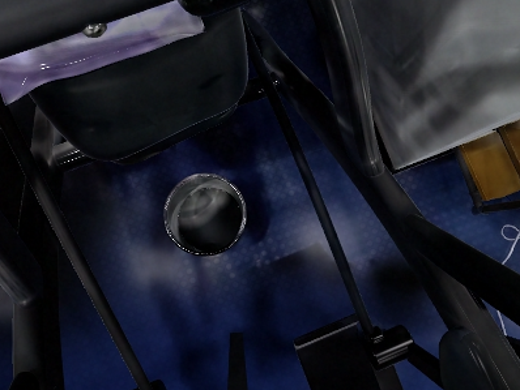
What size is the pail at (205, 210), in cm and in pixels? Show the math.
True span ≈ 24.1 cm
Edge pixels: (205, 173), (205, 256)
Span in pixels = 256 - 173 = 83 px
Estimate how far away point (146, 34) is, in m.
0.427
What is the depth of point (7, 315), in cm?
134.4
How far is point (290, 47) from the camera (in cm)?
150.5
